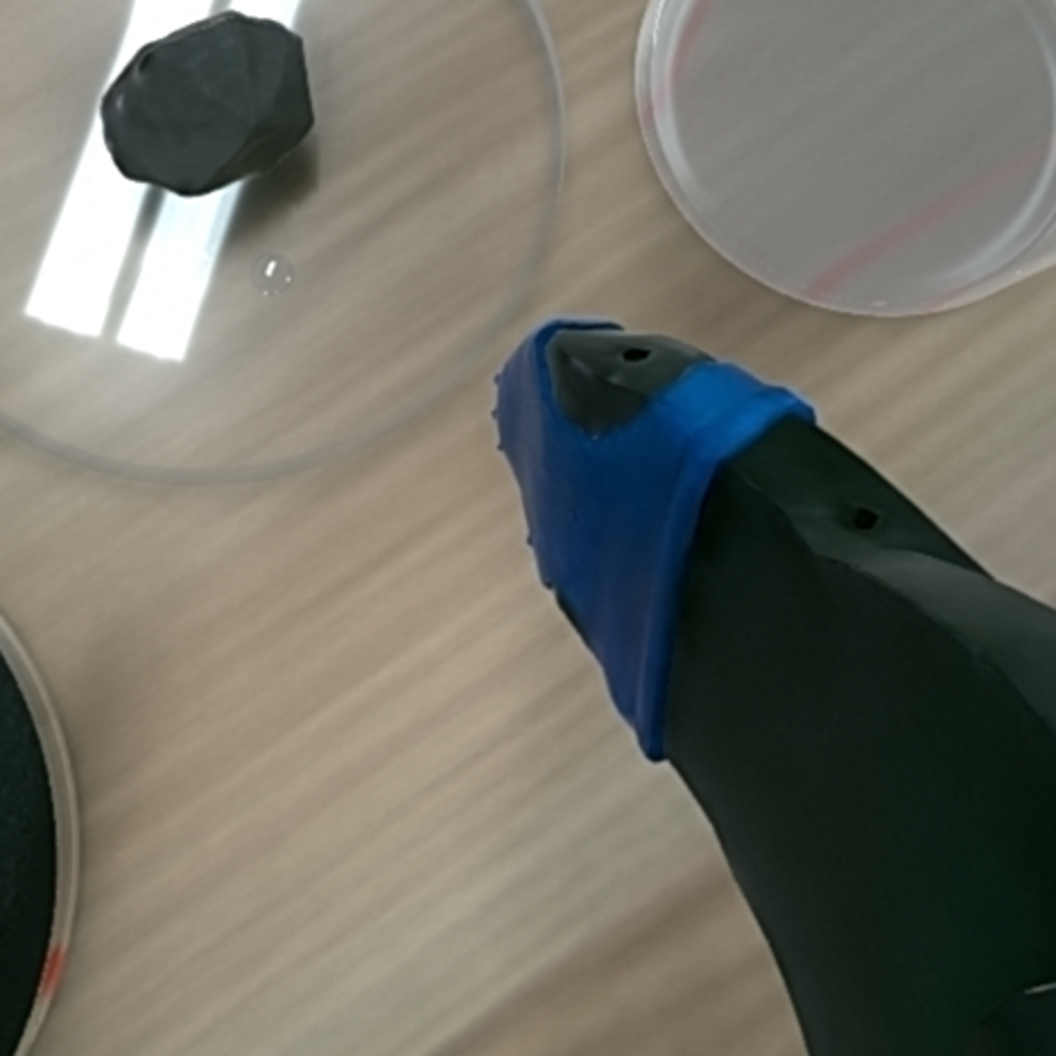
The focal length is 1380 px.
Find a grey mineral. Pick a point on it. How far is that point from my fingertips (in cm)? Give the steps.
Where the fingertips would meet: at (246, 361), depth ~ 11.9 cm
Grey mineral: at (166, 102), depth ~ 16.5 cm
Forward = object depth - fingertip depth = 16.5 - 11.9 = 4.6 cm
Right of the fingertips ~ -1.3 cm
Down from the fingertips ~ -3.1 cm
Distance = sqrt(forward**2 + right**2 + down**2) = sqrt(4.6**2 + (-1.3)**2 + (-3.1)**2) = 5.7 cm
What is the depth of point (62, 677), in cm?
16.6
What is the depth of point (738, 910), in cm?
16.2
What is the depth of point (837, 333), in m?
0.177
